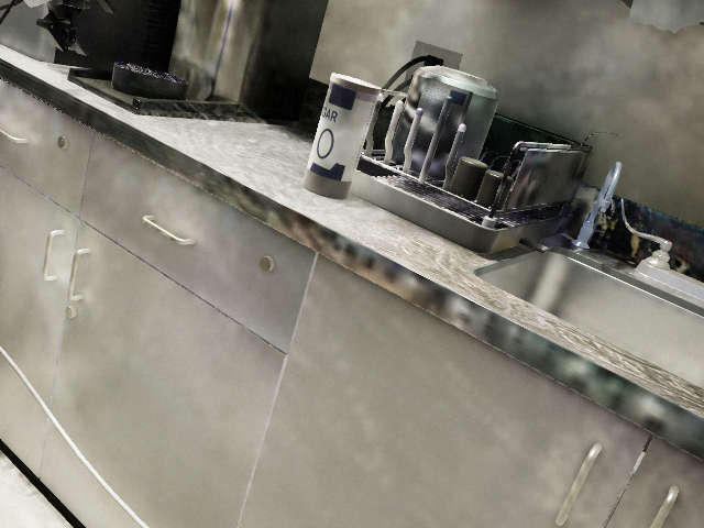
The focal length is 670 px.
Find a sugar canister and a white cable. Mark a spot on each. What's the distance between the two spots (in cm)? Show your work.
Sugar canister: pixel (332, 171), depth ≈ 101.1 cm
White cable: pixel (70, 442), depth ≈ 76.2 cm
Offset across the image ≈ 45.1 cm
Depth offset = 101.1 - 76.2 = 24.9 cm
Total distance = sqrt(offset across the image^2 + depth offset^2) = sqrt(45.1^2 + 24.9^2) = 51.5 cm
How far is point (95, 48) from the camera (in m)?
1.437
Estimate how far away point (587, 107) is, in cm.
128.6
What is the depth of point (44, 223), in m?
1.283
